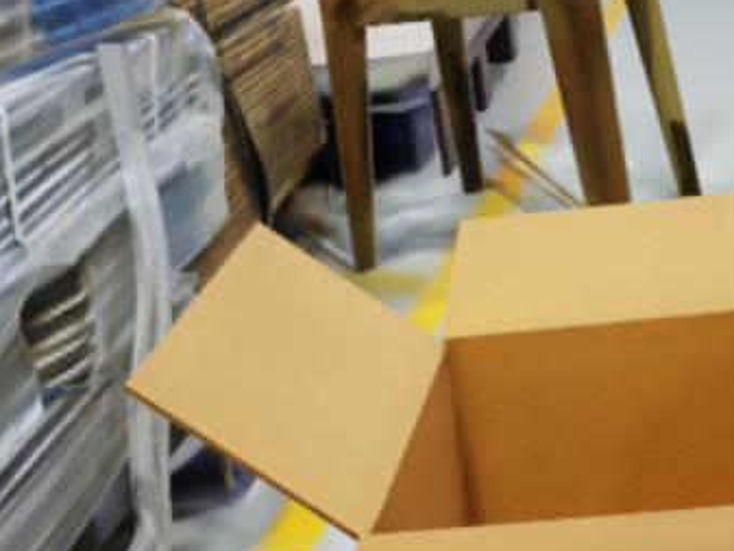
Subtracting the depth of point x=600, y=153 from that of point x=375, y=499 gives -3.7 ft.
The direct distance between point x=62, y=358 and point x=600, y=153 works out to 3.4 ft.
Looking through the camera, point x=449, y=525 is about 3.8 ft away.
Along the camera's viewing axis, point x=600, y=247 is 4.1 ft out.
